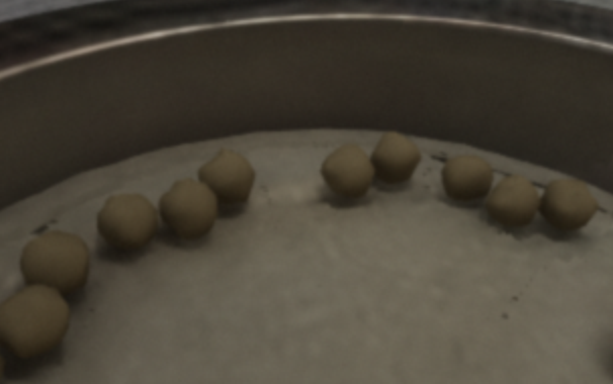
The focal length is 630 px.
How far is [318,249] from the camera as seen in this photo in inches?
2.87

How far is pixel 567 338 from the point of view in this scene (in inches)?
2.50

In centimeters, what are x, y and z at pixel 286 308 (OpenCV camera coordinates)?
(-0.2, 1.2, 6.6)

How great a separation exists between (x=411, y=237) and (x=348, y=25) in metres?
0.033

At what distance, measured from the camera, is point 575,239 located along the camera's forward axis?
77mm

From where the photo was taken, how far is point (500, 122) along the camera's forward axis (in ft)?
0.303

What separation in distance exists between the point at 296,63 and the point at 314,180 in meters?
0.018

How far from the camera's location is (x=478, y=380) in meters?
0.060

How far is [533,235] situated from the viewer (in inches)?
3.04

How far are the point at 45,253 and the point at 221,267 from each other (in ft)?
0.059

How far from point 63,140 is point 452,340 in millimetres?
52

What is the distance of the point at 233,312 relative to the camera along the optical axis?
0.066m

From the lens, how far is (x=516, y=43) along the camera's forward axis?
0.086 metres

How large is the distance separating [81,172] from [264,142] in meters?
0.025

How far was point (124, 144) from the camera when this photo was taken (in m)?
0.085

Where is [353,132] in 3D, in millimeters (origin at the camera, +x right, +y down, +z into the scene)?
(7, -9, 95)

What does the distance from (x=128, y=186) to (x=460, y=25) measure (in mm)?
51

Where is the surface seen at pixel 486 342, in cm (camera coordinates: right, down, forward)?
(1.8, 1.5, 6.3)
